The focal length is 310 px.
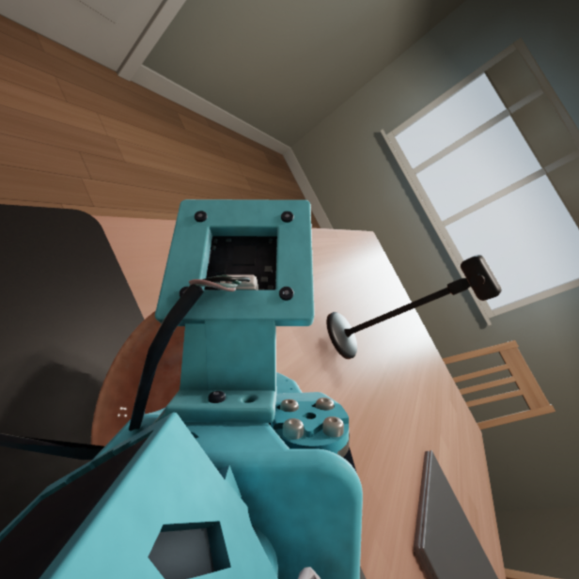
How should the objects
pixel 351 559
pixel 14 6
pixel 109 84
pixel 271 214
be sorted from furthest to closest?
pixel 109 84 → pixel 14 6 → pixel 271 214 → pixel 351 559

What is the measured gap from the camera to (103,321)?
21.9cm

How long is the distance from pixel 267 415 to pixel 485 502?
99.3cm

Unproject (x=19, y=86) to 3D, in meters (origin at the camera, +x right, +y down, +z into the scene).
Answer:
(-0.978, -0.735, 1.102)

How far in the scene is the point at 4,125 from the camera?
999mm

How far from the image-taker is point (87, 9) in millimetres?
1275

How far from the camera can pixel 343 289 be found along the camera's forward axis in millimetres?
639

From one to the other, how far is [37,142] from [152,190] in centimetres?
43.1

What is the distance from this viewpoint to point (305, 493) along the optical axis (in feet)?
0.204

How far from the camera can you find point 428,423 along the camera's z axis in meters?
0.688

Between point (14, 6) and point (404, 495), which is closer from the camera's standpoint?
point (404, 495)

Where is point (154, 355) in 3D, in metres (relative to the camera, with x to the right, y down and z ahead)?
(-0.035, 0.017, 0.079)

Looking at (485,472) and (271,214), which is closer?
(271,214)

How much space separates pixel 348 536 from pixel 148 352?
0.203 ft

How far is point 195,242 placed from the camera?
0.091 m

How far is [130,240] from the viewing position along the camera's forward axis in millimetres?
270

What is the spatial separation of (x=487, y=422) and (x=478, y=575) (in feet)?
4.164

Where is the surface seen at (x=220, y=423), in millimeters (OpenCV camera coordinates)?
(-17, 32, 74)

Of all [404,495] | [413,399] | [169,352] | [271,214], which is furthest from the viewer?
[413,399]

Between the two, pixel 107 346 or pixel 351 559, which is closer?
pixel 351 559

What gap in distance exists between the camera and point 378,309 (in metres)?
0.771

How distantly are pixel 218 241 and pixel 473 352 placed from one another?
1.880m
